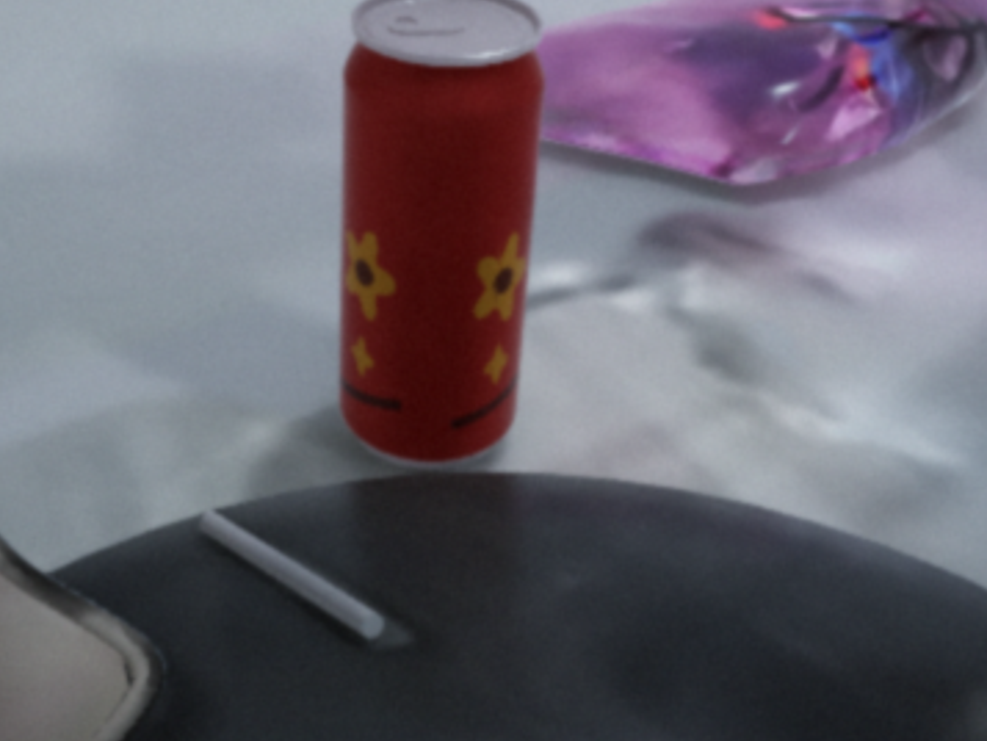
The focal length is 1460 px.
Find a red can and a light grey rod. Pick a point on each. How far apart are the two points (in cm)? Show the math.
Red can: at (440, 205), depth ≈ 40.8 cm
Light grey rod: at (208, 521), depth ≈ 40.2 cm
Difference in the image plane ≈ 10.8 cm
Depth difference = 40.8 - 40.2 = 0.6 cm
Total distance = √(difference in the image plane² + depth difference²) = √(10.8² + 0.6²) = 10.8 cm
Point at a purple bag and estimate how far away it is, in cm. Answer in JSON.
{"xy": [916, 45], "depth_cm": 66.9}
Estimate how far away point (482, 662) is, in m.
0.336
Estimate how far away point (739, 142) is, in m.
0.616
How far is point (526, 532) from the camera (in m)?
0.397
